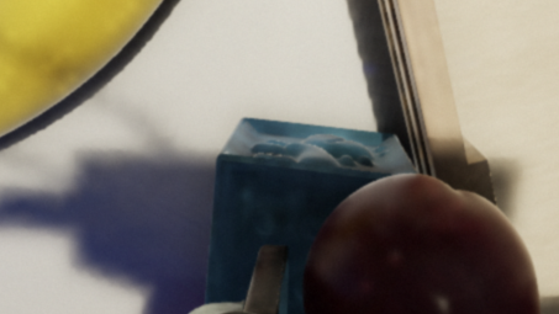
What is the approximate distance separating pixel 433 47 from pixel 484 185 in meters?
0.039

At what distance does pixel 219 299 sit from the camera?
0.172 m

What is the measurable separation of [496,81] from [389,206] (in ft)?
0.294

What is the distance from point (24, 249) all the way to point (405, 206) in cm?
15.5

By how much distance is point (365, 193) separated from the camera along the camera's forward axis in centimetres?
14.2

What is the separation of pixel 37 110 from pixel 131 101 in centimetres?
3.1

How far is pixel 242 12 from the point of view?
20.4 cm

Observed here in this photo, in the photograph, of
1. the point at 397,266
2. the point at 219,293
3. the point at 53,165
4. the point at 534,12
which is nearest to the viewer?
the point at 397,266

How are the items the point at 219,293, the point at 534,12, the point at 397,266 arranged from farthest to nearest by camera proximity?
the point at 534,12
the point at 219,293
the point at 397,266

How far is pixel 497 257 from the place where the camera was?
0.421 ft

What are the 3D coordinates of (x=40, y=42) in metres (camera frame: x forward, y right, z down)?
(0.173, -0.066, -0.032)

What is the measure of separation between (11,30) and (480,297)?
0.138m

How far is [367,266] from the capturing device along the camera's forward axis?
5.06 inches

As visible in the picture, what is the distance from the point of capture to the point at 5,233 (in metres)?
0.229

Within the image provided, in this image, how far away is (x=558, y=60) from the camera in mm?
199

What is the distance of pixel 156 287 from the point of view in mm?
231

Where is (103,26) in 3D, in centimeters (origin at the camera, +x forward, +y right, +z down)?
(17.6, -5.0, -3.7)

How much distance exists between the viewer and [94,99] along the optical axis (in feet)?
0.702

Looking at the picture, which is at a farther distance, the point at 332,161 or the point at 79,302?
the point at 79,302

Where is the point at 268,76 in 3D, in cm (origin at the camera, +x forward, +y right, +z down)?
(20.9, -0.4, -2.7)

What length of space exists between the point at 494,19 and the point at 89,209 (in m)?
0.153

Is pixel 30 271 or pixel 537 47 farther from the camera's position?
pixel 30 271

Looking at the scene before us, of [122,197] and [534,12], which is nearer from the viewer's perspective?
[534,12]
